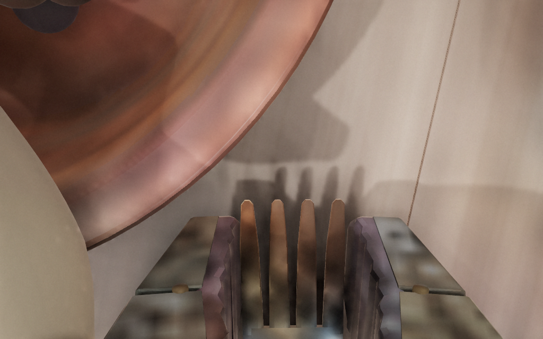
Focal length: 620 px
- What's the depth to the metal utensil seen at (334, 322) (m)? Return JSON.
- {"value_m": 0.163}
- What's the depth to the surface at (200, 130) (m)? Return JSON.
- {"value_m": 0.103}
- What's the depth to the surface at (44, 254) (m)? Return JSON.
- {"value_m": 0.066}
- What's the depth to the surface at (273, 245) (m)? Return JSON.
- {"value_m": 0.150}
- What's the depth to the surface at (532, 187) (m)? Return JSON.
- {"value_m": 0.171}
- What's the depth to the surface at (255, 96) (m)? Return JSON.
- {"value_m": 0.102}
